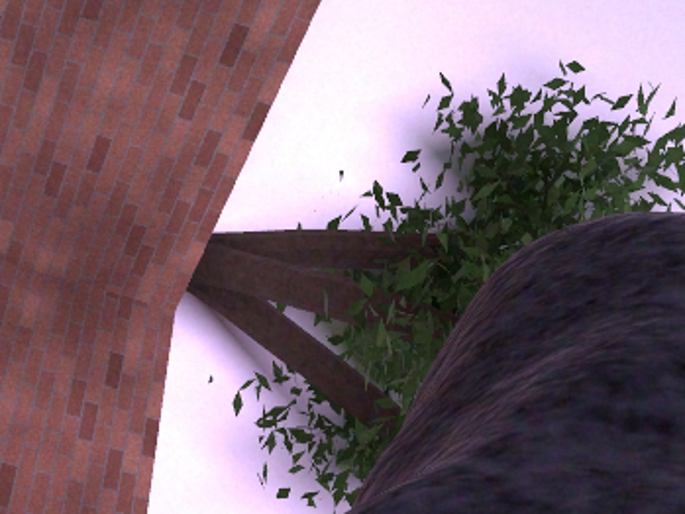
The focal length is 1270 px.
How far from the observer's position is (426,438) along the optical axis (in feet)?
0.74

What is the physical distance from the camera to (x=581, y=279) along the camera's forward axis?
0.25m

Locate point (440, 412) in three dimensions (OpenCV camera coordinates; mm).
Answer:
(18, 29, 233)

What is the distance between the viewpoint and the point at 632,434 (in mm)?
192

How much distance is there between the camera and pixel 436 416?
0.23 meters

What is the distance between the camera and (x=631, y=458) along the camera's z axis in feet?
0.61

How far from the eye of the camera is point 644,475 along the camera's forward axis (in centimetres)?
18.0

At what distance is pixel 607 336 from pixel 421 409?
0.04m

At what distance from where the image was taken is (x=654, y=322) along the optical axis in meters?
0.22

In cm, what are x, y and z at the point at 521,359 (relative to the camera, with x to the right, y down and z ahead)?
(3.2, 1.9, 23.0)

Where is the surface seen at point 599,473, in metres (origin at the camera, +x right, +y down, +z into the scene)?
(0.037, 0.031, 0.182)

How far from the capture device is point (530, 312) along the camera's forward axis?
0.25 m

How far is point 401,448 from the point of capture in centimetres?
23.3
